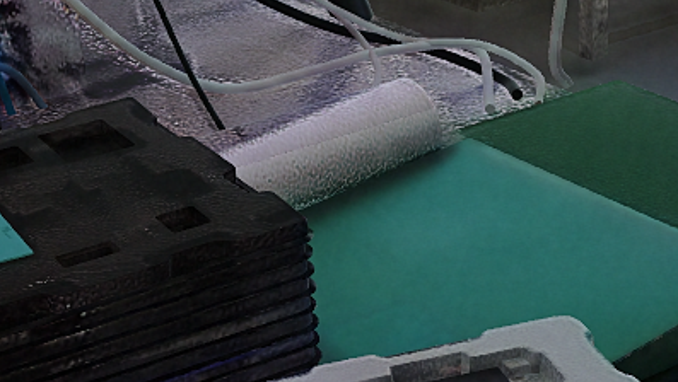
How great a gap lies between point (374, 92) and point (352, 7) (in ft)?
1.677

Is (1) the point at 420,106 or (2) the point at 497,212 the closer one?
(2) the point at 497,212

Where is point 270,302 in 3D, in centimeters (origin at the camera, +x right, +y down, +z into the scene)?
(-3.1, 5.1, 71.7)

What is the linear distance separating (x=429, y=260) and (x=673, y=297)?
14.5cm

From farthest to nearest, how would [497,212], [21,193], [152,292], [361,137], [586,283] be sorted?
1. [361,137]
2. [497,212]
3. [586,283]
4. [21,193]
5. [152,292]

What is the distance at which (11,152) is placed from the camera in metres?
0.827

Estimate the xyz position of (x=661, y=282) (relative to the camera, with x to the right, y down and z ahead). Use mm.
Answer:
(170, 48, 834)

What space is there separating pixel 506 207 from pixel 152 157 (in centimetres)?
24.4

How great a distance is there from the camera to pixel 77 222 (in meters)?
0.730

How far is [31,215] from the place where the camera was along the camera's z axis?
74.1 centimetres

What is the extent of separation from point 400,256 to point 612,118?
28.6cm

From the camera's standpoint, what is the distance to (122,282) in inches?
26.56

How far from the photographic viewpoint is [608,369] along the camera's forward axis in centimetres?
62.8

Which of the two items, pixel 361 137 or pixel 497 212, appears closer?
pixel 497 212

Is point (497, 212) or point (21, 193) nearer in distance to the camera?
point (21, 193)

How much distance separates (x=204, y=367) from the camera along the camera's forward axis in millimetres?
707

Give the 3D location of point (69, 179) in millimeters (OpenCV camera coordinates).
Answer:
(-135, -6, 778)

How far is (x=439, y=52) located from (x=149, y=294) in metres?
0.701

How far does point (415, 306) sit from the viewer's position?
33.66 inches

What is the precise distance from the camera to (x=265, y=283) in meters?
0.713

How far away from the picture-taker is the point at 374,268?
898 millimetres

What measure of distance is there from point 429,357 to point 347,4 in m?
0.917

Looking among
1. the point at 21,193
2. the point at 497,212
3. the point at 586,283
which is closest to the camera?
the point at 21,193
